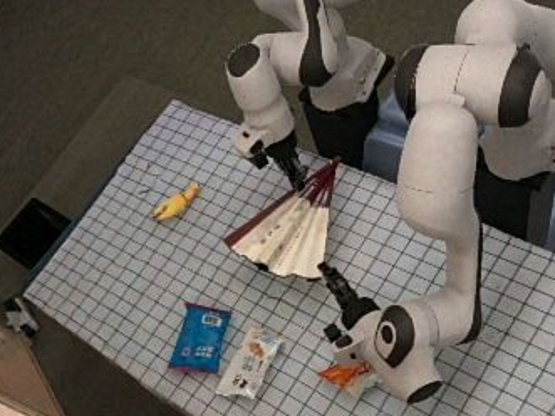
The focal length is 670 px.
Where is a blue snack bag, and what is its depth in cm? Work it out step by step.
Location: (203, 344)
Endpoints: (191, 372), (207, 307)
Span in pixels = √((207 − 191)² + (372 − 307)²) = 67 px
Physical span ≈ 15.6 cm
Depth = focal length × physical span / span in pixels = 670 × 15.6 / 67 = 156.0 cm
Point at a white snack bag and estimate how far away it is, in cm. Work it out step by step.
Location: (248, 371)
Endpoints: (234, 393), (267, 333)
Span in pixels = √((267 − 234)² + (393 − 333)²) = 68 px
Physical span ≈ 15.1 cm
Depth = focal length × physical span / span in pixels = 670 × 15.1 / 68 = 148.8 cm
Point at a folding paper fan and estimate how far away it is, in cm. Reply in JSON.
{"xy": [295, 240], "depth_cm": 144.2}
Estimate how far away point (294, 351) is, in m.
1.486
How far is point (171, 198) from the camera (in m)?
1.737
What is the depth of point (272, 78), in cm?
124.5
